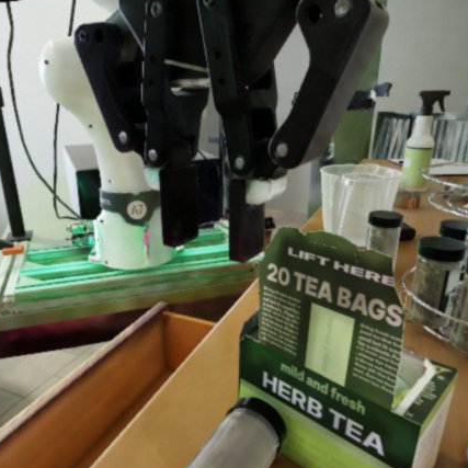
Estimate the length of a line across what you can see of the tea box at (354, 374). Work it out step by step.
Physical span ≈ 14.2 cm
Opposite edges: (238, 343), (451, 401)
Span in the image = √((451 - 238)² + (401 - 343)²) = 221 px
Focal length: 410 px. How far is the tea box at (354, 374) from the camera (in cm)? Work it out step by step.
Distance from the camera = focal length × physical span / span in the image = 410 × 14.2 / 221 = 26.3 cm
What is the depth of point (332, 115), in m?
0.151
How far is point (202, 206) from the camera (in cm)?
110.8
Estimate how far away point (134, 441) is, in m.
0.318
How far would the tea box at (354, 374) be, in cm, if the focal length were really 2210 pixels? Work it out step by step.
Distance from the camera = focal length × physical span / span in the image = 2210 × 14.2 / 221 = 142.0 cm
